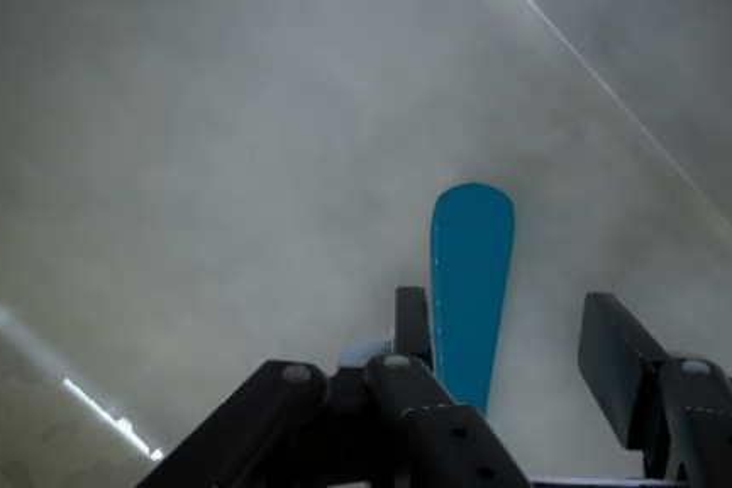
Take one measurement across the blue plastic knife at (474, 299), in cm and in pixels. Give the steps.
Real size ~ 2.0 cm
Opposite edges: (432, 293), (502, 303)
Apparent size = sqrt((502 - 432)**2 + (303 - 293)**2) = 71 px
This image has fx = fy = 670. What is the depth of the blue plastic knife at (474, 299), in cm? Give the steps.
Distance from the camera = focal length * real size / apparent size = 670 * 2.0 / 71 = 18.9 cm
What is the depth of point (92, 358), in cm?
19.7
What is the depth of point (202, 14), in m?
0.182
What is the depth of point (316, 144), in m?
0.189
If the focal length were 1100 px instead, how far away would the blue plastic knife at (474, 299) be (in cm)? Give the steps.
Distance from the camera = focal length * real size / apparent size = 1100 * 2.0 / 71 = 31.0 cm
